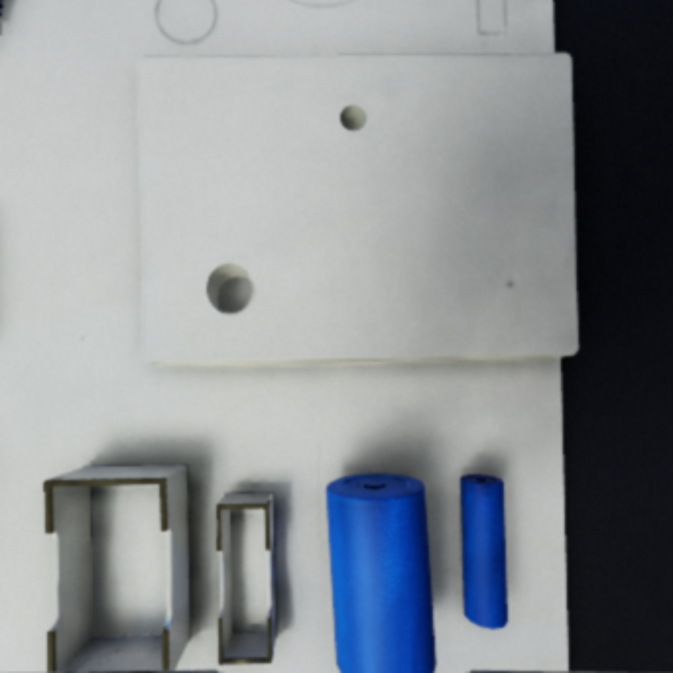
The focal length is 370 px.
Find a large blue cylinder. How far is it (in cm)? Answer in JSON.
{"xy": [380, 561], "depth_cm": 10.9}
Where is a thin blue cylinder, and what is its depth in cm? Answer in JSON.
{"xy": [483, 611], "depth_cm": 12.8}
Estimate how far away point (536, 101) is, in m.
0.130
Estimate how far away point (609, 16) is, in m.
0.151
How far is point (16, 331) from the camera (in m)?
0.141
